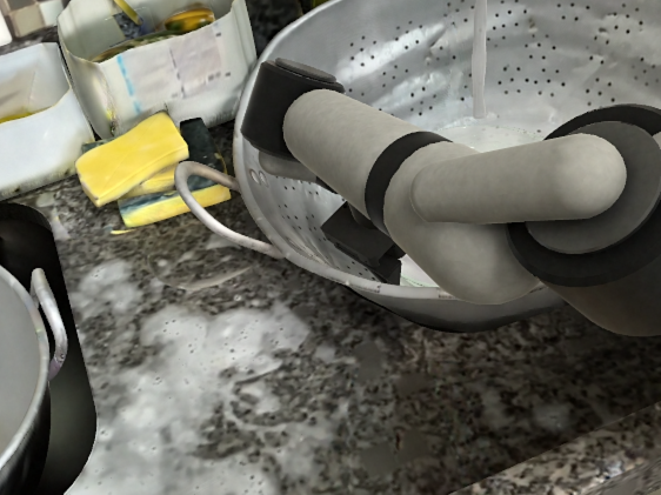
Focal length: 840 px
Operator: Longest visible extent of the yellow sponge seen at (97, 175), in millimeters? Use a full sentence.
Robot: End to end, the yellow sponge seen at (97, 175) spans about 105 mm.
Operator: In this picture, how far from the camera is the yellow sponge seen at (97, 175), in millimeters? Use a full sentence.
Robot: The camera sees the yellow sponge seen at (97, 175) at a depth of 789 mm.
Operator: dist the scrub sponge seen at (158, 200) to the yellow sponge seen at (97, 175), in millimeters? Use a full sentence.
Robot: In the real scene, the scrub sponge seen at (158, 200) and the yellow sponge seen at (97, 175) are separated by 61 mm, point to point.
